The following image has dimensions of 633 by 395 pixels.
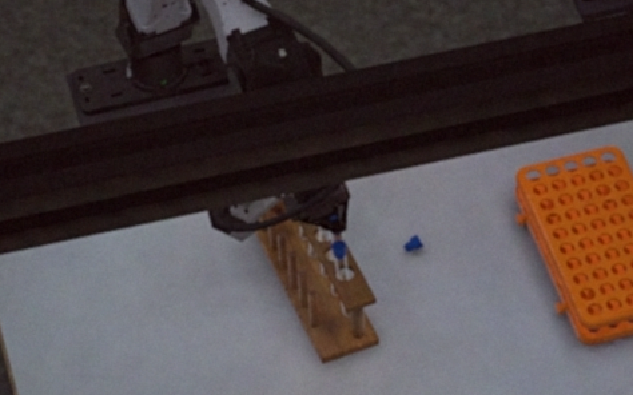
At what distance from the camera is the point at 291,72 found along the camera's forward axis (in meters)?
2.703

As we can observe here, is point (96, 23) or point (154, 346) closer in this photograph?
point (154, 346)

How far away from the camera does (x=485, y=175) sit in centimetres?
311.9

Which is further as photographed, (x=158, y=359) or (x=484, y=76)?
(x=158, y=359)

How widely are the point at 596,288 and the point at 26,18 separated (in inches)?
57.35

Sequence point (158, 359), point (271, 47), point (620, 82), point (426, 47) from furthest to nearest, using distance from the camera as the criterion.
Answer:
point (426, 47), point (158, 359), point (271, 47), point (620, 82)

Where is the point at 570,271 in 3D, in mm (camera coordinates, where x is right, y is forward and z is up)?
(279, 2965, -81)

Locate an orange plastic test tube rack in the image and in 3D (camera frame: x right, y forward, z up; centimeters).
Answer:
(573,207), at (28.8, 302.4, -1.1)

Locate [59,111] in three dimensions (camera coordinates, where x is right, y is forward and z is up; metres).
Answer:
(-0.382, 4.009, 0.128)

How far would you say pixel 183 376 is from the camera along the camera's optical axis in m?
2.947

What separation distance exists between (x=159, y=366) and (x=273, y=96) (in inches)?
64.32

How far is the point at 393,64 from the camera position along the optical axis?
135.9 centimetres

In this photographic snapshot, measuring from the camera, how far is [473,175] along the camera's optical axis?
10.234 ft

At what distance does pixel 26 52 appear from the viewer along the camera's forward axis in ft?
13.421

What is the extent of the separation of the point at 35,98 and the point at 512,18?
2.394ft

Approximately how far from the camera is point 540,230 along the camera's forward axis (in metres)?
3.008

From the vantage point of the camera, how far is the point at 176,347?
2973 mm

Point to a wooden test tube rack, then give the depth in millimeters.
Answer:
(286, 243), 2992 millimeters

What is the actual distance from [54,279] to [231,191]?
172.0 centimetres
